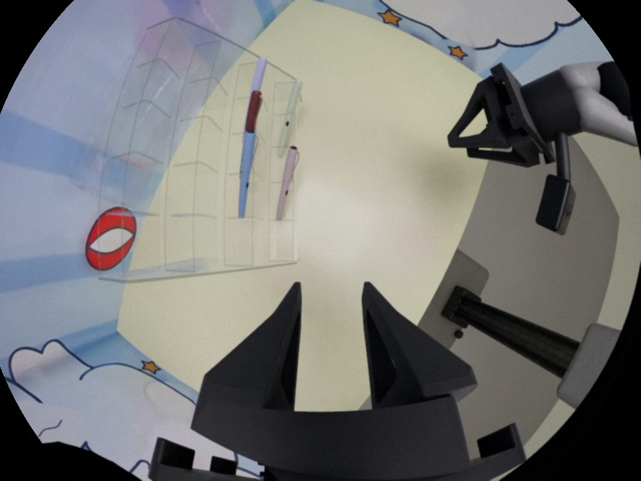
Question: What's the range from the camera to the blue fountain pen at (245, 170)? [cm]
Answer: 28.4 cm

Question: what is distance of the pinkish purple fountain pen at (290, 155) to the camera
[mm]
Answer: 318 mm

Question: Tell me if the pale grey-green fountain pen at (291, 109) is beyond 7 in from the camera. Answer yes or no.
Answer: Yes

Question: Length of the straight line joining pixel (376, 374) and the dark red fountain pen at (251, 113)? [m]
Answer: 0.306 m

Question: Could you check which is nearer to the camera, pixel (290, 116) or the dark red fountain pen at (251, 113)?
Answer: The dark red fountain pen at (251, 113)

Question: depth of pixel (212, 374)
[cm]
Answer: 5.4 cm

